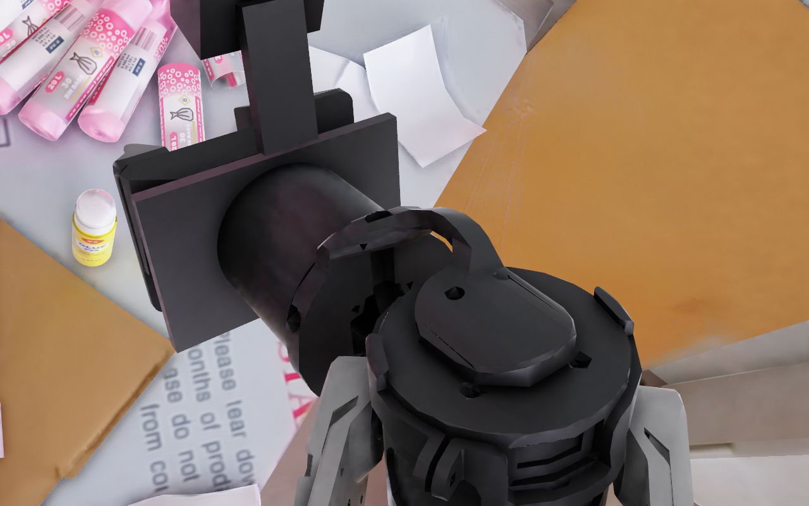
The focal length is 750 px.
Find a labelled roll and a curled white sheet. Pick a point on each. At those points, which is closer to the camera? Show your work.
Labelled roll: pixel (107, 117), depth ~ 51.7 cm
Curled white sheet: pixel (424, 132), depth ~ 63.8 cm
Depths: 51.7 < 63.8
Closer: labelled roll
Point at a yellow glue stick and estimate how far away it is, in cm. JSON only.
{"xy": [97, 229], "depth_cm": 44.1}
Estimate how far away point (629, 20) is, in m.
0.683
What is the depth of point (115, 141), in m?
0.533
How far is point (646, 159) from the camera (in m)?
0.789
